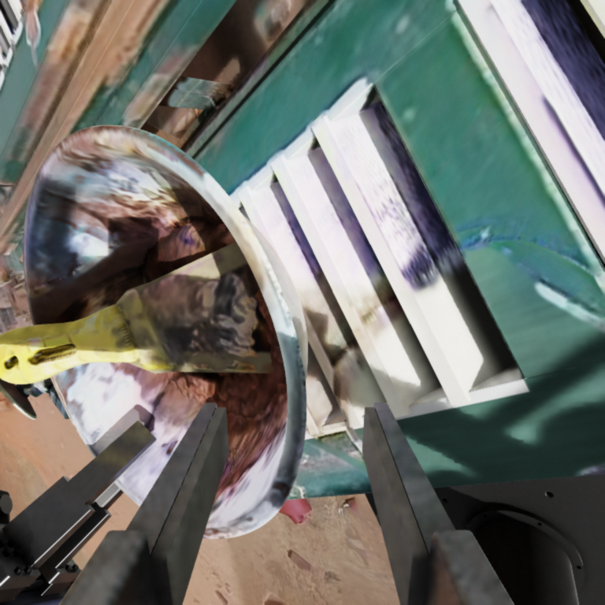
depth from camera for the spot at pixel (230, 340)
20.0 cm
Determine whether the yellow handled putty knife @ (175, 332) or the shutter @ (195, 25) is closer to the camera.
The yellow handled putty knife
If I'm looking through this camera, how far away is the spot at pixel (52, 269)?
21.7 cm
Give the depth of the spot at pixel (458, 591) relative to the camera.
4.9 cm
